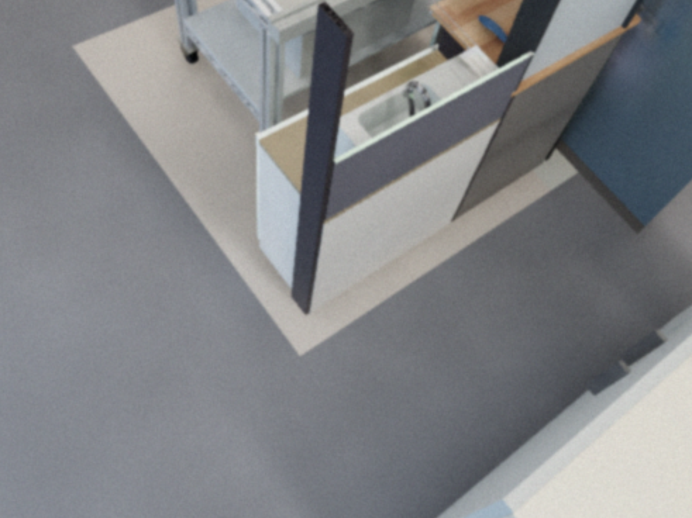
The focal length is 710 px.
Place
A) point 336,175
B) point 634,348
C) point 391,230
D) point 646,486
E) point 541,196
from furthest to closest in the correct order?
1. point 541,196
2. point 391,230
3. point 634,348
4. point 336,175
5. point 646,486

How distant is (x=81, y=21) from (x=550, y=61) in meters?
1.299

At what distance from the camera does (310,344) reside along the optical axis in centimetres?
163.0

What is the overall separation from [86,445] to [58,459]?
0.058 meters

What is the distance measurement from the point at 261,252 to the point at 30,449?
2.125 ft

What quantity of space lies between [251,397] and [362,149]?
2.235 feet

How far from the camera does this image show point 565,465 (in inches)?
33.87

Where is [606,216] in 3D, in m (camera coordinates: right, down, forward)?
(0.705, -0.116, 1.880)

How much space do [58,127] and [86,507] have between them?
936 millimetres

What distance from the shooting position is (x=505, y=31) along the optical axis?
142.9 cm

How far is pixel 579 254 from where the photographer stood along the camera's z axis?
181.7 cm

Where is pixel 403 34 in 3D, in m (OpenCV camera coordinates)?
(0.151, -0.582, 1.831)

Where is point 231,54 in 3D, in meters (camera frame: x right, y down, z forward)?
(-0.276, -0.498, 1.739)

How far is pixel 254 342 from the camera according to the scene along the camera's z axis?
161.8 centimetres

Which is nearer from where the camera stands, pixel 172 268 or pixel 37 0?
pixel 172 268

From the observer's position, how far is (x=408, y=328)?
1673 mm

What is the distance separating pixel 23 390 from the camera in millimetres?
1519

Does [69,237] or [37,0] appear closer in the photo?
[69,237]

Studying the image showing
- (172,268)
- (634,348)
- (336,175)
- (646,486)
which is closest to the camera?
(646,486)

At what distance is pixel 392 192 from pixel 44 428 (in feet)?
2.849

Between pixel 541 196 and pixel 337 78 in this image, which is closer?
pixel 337 78

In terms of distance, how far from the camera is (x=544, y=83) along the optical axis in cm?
143.1

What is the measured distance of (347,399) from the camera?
1582mm
